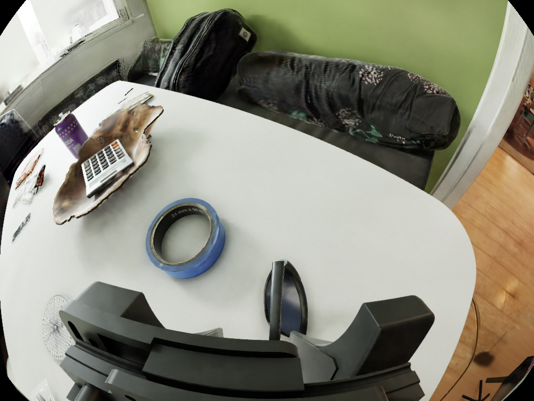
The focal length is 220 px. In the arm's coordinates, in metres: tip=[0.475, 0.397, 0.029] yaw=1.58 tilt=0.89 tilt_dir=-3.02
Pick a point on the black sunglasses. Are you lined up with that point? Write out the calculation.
Black sunglasses: at (284, 308)
Spot straight below the gripper: (264, 335)
Gap right in the picture ≈ 0.020 m
Gap up in the picture ≈ 0.027 m
Picture right, in the arm's axes = (cos(yaw), sin(yaw)) = (cos(1.58), sin(1.58)) = (-0.009, 1.000)
Picture up, in the arm's axes = (-sin(yaw), cos(yaw)) = (-1.000, -0.009)
Move = gap right × picture right + gap up × picture up = 0.020 × (-0.009, 1.000) + 0.027 × (-1.000, -0.009) = (-0.027, 0.020) m
Goal = tip + move = (0.475, 0.397) + (-0.027, 0.020) = (0.448, 0.417) m
Distance to move = √((-0.027)² + 0.020²) = 0.034 m
Lined up (within 0.02 m)? 0.034 ≥ 0.02, so no
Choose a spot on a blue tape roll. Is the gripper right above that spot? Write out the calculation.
Blue tape roll: at (151, 239)
Spot straight below the gripper: (264, 335)
Gap right in the picture ≈ -0.132 m
Gap up in the picture ≈ 0.091 m
Picture right, in the arm's axes = (cos(yaw), sin(yaw)) = (cos(1.58), sin(1.58)) = (-0.009, 1.000)
Picture up, in the arm's axes = (-sin(yaw), cos(yaw)) = (-1.000, -0.009)
Move = gap right × picture right + gap up × picture up = -0.132 × (-0.009, 1.000) + 0.091 × (-1.000, -0.009) = (-0.090, -0.133) m
Goal = tip + move = (0.475, 0.397) + (-0.090, -0.133) = (0.385, 0.264) m
Distance to move = √((-0.090)² + (-0.133)²) = 0.161 m
Lined up (within 0.02 m)? 0.161 ≥ 0.02, so no
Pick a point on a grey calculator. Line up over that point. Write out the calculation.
Grey calculator: at (113, 168)
Spot straight below the gripper: (264, 335)
Gap right in the picture ≈ -0.264 m
Gap up in the picture ≈ 0.214 m
Picture right, in the arm's axes = (cos(yaw), sin(yaw)) = (cos(1.58), sin(1.58)) = (-0.009, 1.000)
Picture up, in the arm's axes = (-sin(yaw), cos(yaw)) = (-1.000, -0.009)
Move = gap right × picture right + gap up × picture up = -0.264 × (-0.009, 1.000) + 0.214 × (-1.000, -0.009) = (-0.212, -0.266) m
Goal = tip + move = (0.475, 0.397) + (-0.212, -0.266) = (0.263, 0.131) m
Distance to move = √((-0.212)² + (-0.266)²) = 0.340 m
Lined up already (within 0.02 m)? 0.340 ≥ 0.02, so no
